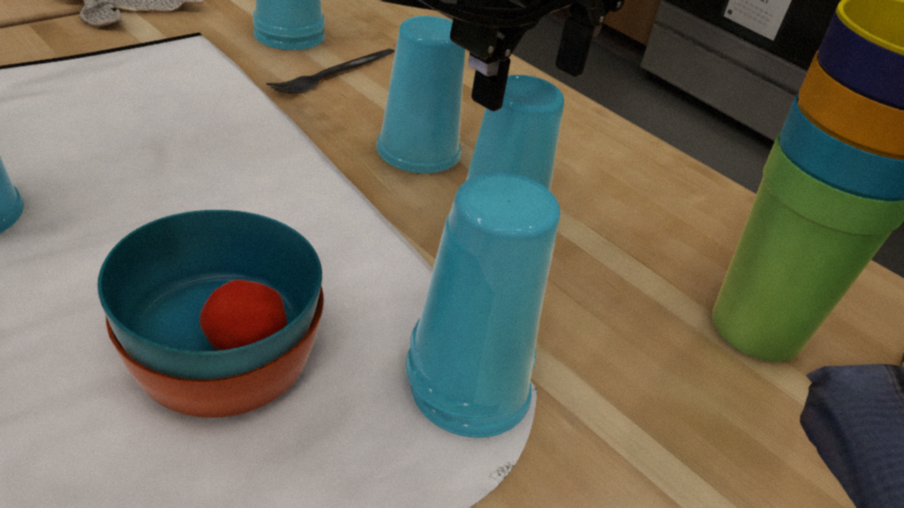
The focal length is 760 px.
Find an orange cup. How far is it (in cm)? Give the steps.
Pixel: (870, 129)
Edge pixels: (836, 139), (865, 97)
Span in pixels = sqrt((865 - 836)**2 + (139 - 97)**2) = 51 px
True span ~ 2.8 cm
Distance = focal length * true span / span in pixels = 760 * 2.8 / 51 = 41.7 cm
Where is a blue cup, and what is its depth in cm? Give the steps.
Pixel: (408, 128)
Edge pixels: (417, 172), (424, 15)
Span in pixels = sqrt((424 - 417)**2 + (172 - 15)**2) = 157 px
True span ~ 12.9 cm
Distance = focal length * true span / span in pixels = 760 * 12.9 / 157 = 62.4 cm
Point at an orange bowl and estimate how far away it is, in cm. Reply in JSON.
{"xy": [217, 401], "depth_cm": 41.6}
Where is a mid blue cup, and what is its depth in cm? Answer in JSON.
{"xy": [837, 165], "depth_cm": 42.6}
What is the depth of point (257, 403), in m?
0.44
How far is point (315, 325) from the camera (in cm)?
43.7
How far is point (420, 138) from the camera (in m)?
0.64
